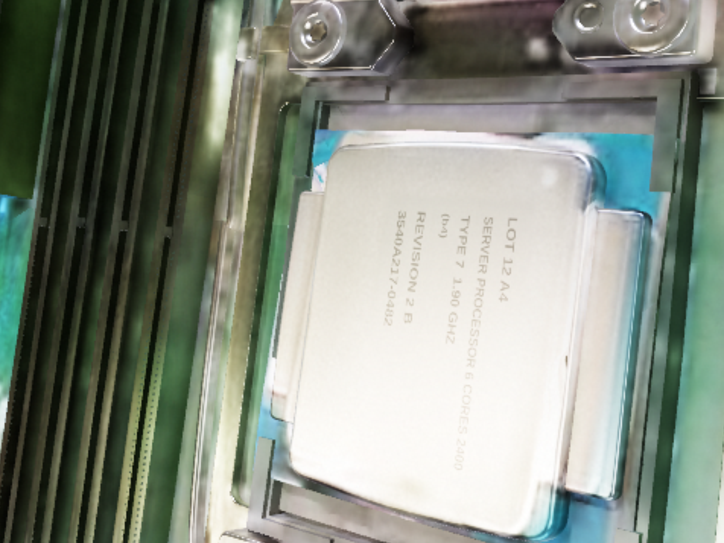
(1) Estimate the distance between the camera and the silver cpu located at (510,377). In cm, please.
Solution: 11.7 cm
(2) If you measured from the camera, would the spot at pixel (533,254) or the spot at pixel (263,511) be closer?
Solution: the spot at pixel (533,254)
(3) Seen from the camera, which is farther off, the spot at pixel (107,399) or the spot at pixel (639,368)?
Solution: the spot at pixel (107,399)
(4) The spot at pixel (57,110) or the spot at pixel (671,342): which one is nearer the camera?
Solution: the spot at pixel (671,342)
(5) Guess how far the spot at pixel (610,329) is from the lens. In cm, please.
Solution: 11.2 cm
